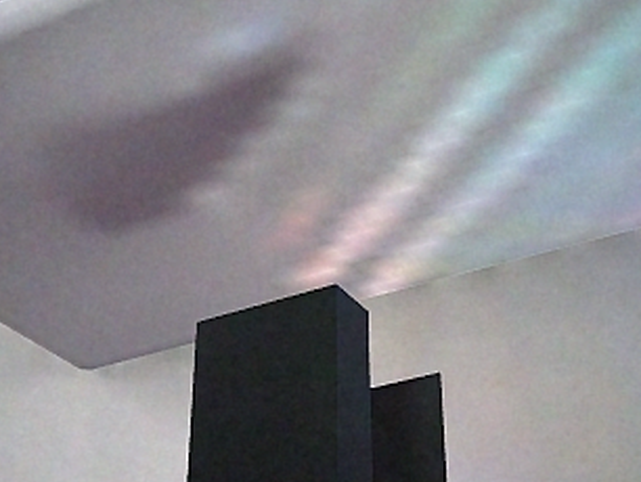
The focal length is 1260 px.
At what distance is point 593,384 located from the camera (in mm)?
142

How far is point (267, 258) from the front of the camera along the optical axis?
0.154 metres

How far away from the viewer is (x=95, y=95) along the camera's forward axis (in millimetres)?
125

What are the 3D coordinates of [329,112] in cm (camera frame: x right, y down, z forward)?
(0.1, -1.3, 12.8)

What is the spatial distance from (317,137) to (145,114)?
0.018m

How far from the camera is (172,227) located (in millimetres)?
148

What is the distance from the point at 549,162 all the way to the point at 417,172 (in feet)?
0.047

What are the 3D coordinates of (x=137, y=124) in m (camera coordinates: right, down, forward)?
(-0.019, -0.012, 0.130)

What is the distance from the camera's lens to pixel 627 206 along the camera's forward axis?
0.144 metres

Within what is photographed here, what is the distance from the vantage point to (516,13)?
0.115m

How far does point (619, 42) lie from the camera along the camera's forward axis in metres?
0.118

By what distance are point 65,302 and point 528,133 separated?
2.64 inches

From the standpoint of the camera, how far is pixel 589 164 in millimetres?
136

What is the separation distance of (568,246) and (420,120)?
0.106ft

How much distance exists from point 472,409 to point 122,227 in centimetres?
4.6

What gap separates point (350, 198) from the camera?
0.142 meters

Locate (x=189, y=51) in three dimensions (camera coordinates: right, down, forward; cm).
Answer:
(-1.3, -1.8, 11.9)
